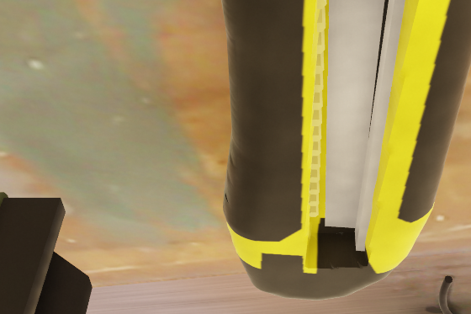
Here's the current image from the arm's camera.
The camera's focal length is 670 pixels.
How far left or right should I steer the arm to line up with the spot at (398, 220), in mm?
right 22
What's the camera depth reading for the spot at (398, 220), in mm? Leave out the unit.
137
